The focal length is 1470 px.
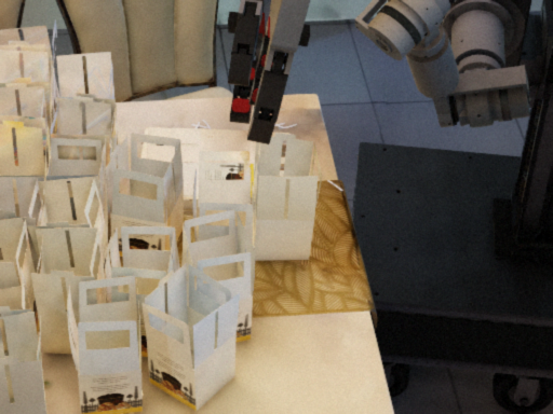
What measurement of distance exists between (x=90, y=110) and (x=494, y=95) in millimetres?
746

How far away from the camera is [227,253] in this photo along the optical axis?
251.9 centimetres

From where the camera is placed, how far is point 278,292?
8.580 ft

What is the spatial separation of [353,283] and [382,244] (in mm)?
542

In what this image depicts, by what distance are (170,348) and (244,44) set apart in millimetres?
663

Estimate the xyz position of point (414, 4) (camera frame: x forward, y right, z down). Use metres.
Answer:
(2.184, 0.205, -0.302)

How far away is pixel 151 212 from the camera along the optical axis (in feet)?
8.44

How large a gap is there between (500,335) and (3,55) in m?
1.17

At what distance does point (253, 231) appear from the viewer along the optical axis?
2.61m

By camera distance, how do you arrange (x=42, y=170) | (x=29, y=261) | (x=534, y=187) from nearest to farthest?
(x=29, y=261) < (x=42, y=170) < (x=534, y=187)

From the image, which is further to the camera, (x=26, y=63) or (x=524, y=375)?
(x=524, y=375)

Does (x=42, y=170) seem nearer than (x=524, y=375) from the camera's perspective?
Yes

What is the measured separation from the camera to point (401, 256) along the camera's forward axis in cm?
314.9

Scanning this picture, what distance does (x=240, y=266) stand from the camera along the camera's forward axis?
252.3cm

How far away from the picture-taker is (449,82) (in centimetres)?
237.8

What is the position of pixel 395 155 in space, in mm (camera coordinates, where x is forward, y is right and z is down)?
(3395, 277, -119)

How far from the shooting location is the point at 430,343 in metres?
3.11
